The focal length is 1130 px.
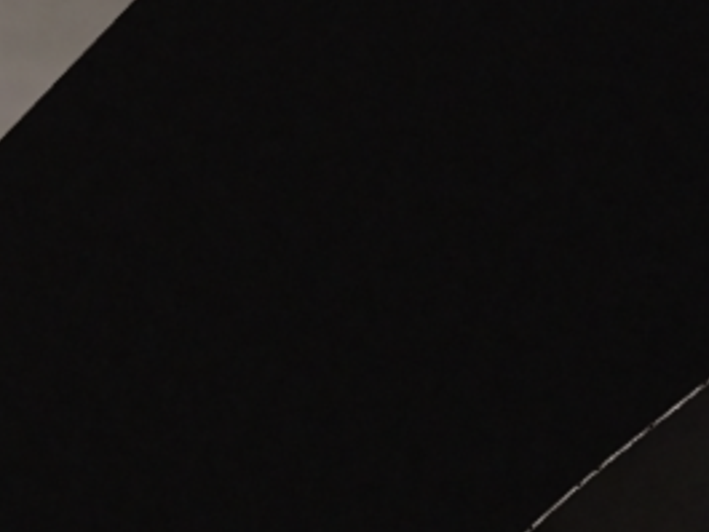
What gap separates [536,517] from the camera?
10.6 cm

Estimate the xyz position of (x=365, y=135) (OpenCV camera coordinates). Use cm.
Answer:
(0.1, -1.6, 14.9)

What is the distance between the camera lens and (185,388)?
14.2 cm

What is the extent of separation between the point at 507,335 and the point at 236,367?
0.037 m

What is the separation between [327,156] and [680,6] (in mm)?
46

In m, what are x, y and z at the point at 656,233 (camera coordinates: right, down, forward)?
(0.029, -0.003, 0.114)

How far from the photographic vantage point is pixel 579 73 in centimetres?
13.2

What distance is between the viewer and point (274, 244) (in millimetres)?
147

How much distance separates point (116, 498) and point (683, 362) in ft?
0.235

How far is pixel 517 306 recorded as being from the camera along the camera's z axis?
0.119 meters

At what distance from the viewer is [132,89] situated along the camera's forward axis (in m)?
0.190

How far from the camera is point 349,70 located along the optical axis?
6.21 inches

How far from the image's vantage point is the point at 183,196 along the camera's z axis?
16.5cm

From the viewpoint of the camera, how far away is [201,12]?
190 mm

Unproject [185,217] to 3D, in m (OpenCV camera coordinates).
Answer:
(-0.024, -0.007, 0.162)
